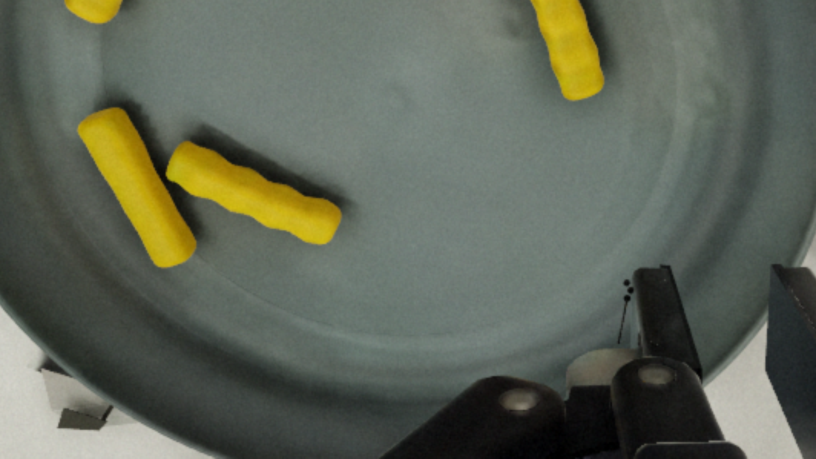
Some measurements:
| lateral and vertical fingertip move to the yellow fry @ [559, 19] (mm; count right and down as positive) | [-28, -41] |
| approach-axis distance from the jaw tips to the yellow fry @ [559, 19] (mm) | 102 |
| finger-to-spot at [284, 293] gap (mm) | 185 |
